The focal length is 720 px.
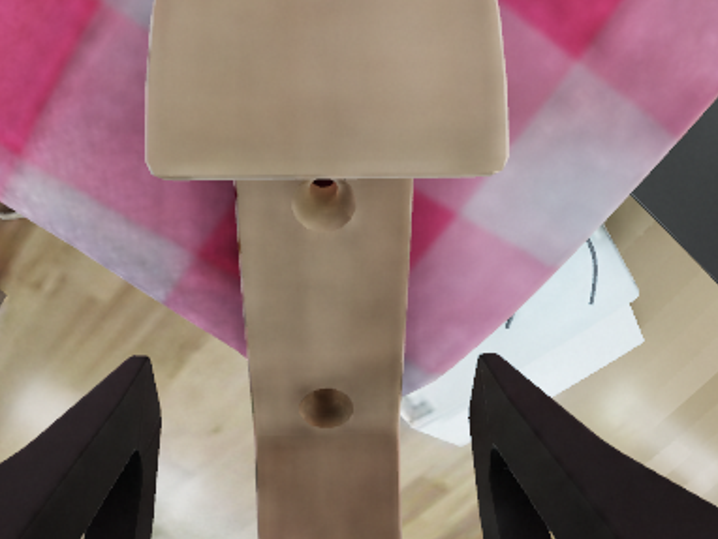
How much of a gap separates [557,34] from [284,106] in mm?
68

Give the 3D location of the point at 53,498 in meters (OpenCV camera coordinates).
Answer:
(-0.030, 0.024, 0.065)

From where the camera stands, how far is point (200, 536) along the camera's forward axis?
4.255 ft

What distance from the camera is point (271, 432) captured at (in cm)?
11.9

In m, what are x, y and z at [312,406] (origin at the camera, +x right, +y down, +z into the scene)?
(-0.008, 0.023, 0.120)

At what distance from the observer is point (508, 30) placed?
3.87 inches

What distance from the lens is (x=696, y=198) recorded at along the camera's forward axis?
71.3 centimetres

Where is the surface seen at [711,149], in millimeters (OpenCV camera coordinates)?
(372, -118, 685)

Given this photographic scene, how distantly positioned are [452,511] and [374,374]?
1.268 meters

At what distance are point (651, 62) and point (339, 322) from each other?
0.205 ft

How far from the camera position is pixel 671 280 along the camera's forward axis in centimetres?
106.3

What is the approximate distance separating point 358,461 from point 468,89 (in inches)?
3.41

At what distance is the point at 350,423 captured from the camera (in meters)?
0.119

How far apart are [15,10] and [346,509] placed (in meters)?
0.097

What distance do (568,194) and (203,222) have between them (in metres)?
0.059

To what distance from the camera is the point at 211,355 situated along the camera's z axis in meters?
1.081

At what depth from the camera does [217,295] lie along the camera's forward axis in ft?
0.395

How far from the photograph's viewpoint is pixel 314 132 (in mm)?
45
